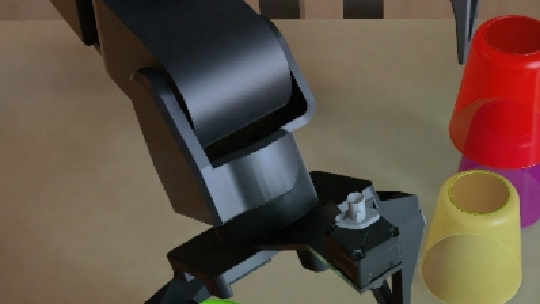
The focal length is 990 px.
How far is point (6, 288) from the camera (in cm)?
75.0
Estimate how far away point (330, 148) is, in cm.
85.2
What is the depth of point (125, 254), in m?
0.77
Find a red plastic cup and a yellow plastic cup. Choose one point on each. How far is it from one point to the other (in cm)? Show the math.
Red plastic cup: pixel (487, 122), depth ≈ 65.6 cm
Yellow plastic cup: pixel (479, 200), depth ≈ 68.8 cm
Difference in the image plane ≈ 5.2 cm
Depth difference = 68.8 - 65.6 = 3.2 cm
Total distance = √(difference in the image plane² + depth difference²) = √(5.2² + 3.2²) = 6.1 cm
